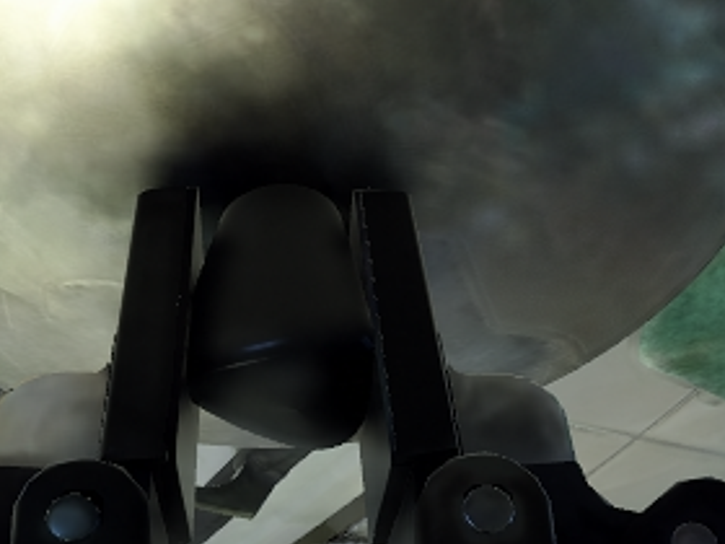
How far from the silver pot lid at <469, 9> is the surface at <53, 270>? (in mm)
65mm.
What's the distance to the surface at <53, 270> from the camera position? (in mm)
113mm.
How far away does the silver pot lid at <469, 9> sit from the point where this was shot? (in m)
0.088m.
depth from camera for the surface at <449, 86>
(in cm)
9.4cm.
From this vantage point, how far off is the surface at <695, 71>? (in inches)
4.0in.
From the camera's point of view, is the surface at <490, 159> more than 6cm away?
Yes.
